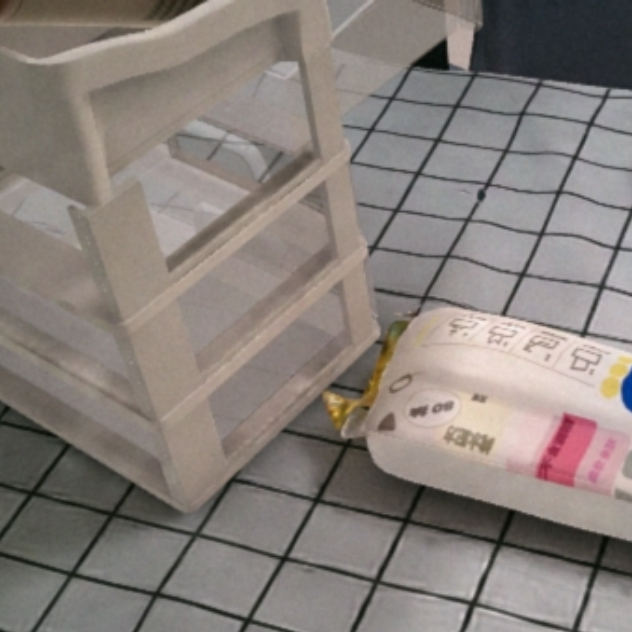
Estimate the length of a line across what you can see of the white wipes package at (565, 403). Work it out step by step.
Physical size ≈ 9.2 cm
Opposite edges: (527, 512), (588, 339)
Size in the image = √((588 - 527)² + (512 - 339)²) = 183 px
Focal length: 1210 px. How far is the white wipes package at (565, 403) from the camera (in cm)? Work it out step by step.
Distance from the camera = focal length × physical size / size in the image = 1210 × 9.2 / 183 = 60.8 cm
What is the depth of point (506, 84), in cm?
84.9
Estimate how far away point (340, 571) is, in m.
0.57
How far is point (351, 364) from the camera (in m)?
0.67
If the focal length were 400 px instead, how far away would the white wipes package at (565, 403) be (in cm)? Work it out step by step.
Distance from the camera = focal length × physical size / size in the image = 400 × 9.2 / 183 = 20.1 cm
